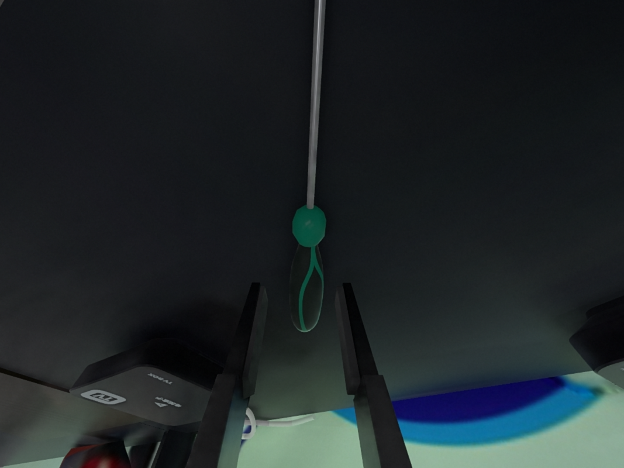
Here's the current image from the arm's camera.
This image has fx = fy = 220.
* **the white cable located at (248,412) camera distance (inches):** 10.8
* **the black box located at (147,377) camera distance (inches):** 5.9
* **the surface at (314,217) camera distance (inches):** 3.8
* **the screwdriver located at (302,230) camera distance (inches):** 3.8
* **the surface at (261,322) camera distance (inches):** 3.8
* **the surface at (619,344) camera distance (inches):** 5.3
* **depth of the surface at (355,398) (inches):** 3.2
